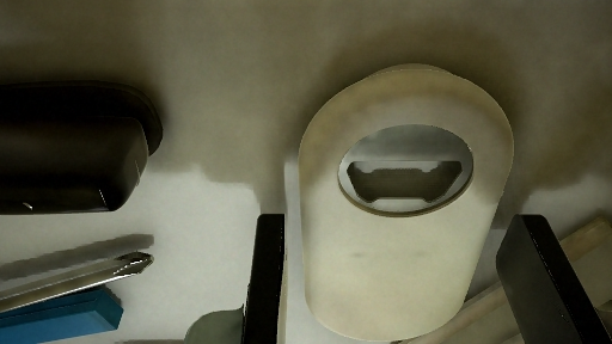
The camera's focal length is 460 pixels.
Between point (38, 325) and the white oblong utensil at (392, 249), the one that comes first in depth is the white oblong utensil at (392, 249).
Between point (301, 1) and point (436, 305), the one more in the foreground is point (301, 1).
Judging by eye, point (558, 183) is twelve centimetres from the camera.
The image puts point (410, 292) at a depth of fourteen centimetres.
The distance between the lens and point (471, 240) is twelve centimetres.
The estimated depth of point (292, 332) from the camera is seventeen centimetres.
